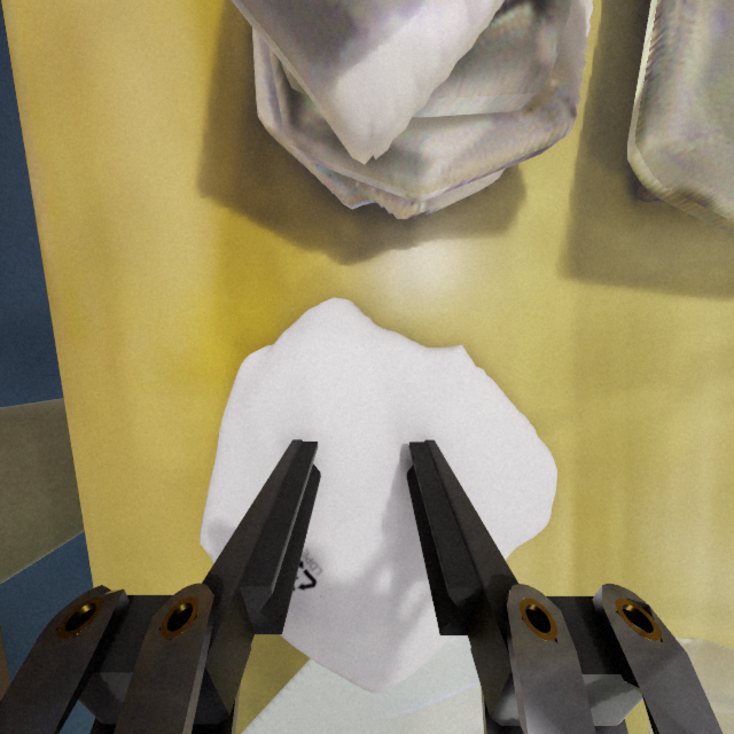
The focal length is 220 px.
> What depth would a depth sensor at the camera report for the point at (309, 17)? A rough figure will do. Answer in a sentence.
The camera's distance to the point at (309, 17) comes out to 7 cm.
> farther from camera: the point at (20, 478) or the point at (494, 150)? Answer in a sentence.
Of the point at (20, 478) and the point at (494, 150), the one farther from the camera is the point at (20, 478).
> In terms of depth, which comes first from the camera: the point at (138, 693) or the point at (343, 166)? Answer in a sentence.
The point at (138, 693) and the point at (343, 166) differ in depth, and the closer of them is the point at (138, 693).
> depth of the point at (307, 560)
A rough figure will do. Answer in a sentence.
The distance from the camera to the point at (307, 560) is 11 cm.
